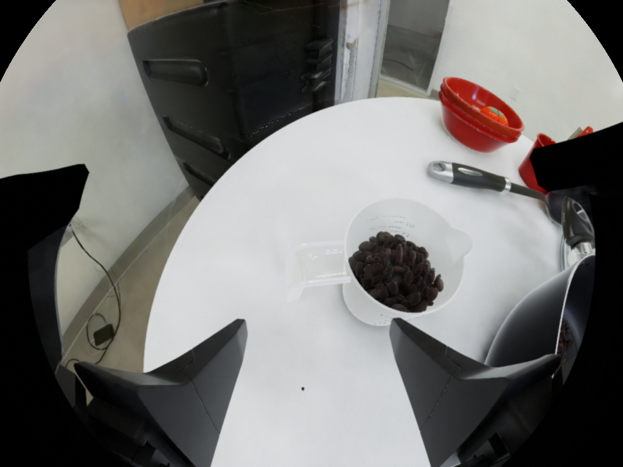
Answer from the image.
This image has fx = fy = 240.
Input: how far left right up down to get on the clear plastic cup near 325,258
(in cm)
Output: 0.5 right, 2.1 up
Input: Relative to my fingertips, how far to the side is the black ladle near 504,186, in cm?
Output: 26.1 right
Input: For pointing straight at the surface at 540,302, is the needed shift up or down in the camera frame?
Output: down
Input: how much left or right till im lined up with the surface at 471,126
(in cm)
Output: 23.1 right
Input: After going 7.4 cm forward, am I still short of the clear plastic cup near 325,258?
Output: No
